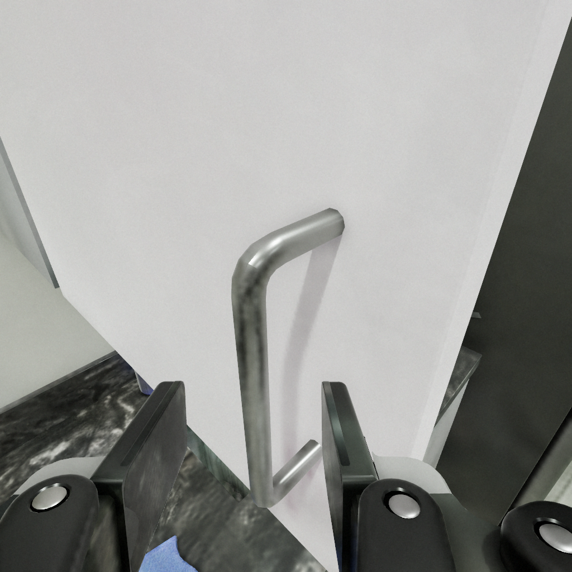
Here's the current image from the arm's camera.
less depth (point x=465, y=34 vs point x=279, y=492):
point x=465, y=34
shallower of point x=139, y=334 and point x=295, y=430:
point x=295, y=430
point x=247, y=102 compared to point x=356, y=470, nearer:
point x=356, y=470
distance from camera to point x=229, y=221 (cm):
12.8
3D dist point x=247, y=102 to point x=229, y=221 (cm):
4.0
